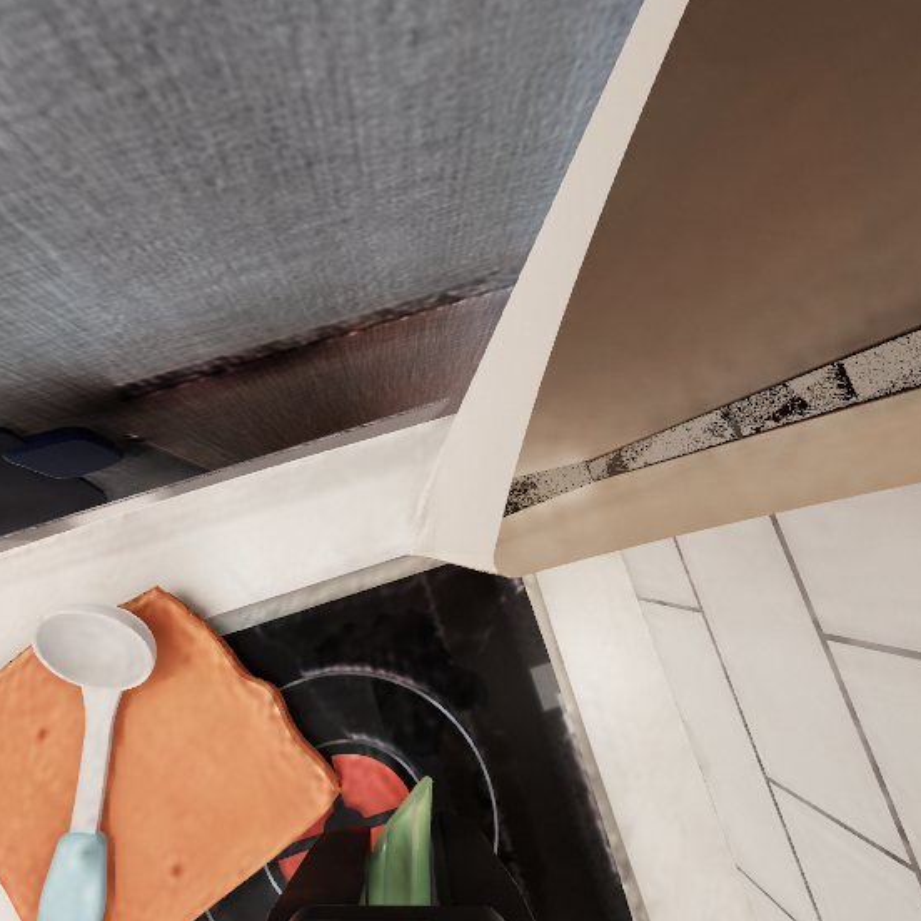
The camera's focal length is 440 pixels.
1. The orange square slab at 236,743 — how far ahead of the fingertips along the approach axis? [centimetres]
3.6 centimetres ahead.
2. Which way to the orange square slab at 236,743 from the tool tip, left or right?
It's left for the orange square slab at 236,743.
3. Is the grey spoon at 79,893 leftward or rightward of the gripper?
Left, judging by the image.
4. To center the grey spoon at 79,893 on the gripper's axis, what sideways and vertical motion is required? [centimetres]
Go 10.2 centimetres left and 2.7 centimetres down.
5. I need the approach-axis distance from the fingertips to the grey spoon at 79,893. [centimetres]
3.0 centimetres or so.
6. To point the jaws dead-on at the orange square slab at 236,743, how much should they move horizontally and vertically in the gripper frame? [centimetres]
Go 5.6 centimetres left and 1.5 centimetres up.
